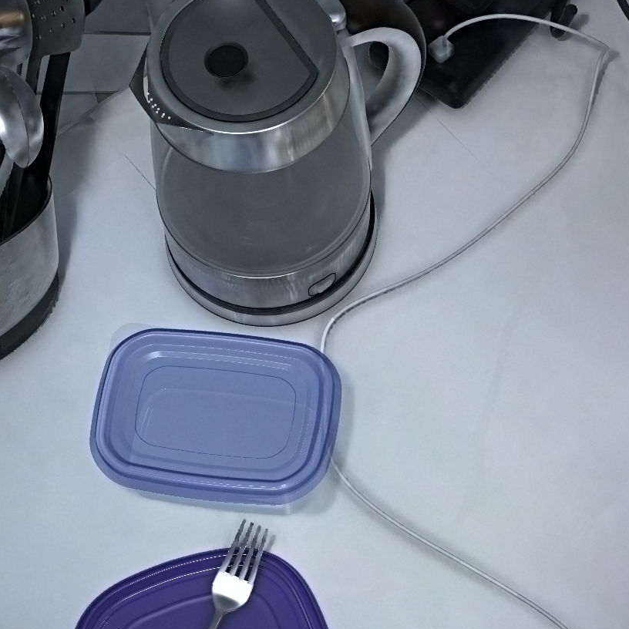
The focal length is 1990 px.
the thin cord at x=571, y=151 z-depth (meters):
1.48
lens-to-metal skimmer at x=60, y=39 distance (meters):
1.28
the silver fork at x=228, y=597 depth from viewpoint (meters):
1.34
